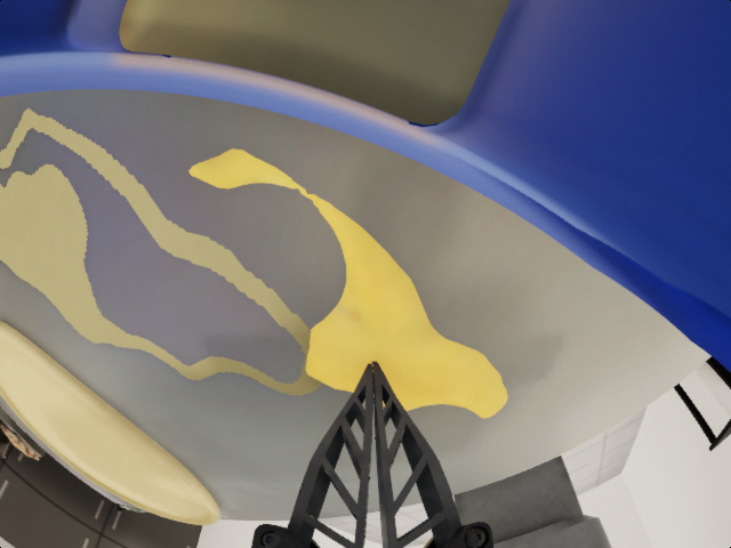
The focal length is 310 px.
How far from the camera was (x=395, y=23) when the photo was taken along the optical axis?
0.047 meters

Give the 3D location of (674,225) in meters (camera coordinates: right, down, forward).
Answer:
(0.019, -0.003, 0.013)

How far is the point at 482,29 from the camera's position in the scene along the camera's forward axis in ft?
0.155

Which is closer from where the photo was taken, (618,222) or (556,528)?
(618,222)

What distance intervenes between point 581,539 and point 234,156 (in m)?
0.336

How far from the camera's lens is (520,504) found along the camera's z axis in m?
0.213

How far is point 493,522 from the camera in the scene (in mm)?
212

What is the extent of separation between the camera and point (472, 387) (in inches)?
4.60

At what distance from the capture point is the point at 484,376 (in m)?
0.117

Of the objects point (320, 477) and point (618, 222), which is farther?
point (320, 477)

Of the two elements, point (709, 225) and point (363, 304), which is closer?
point (709, 225)

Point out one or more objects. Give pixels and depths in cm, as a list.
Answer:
- round yellow pizza dough [58,393]: 14.7 cm

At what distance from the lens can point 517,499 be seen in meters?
0.219

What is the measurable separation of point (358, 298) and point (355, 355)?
0.022m

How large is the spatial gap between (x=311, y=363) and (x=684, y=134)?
0.396ft

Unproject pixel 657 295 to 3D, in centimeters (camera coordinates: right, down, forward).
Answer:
(1.6, 0.1, 1.2)

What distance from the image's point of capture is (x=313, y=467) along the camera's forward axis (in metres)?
0.068
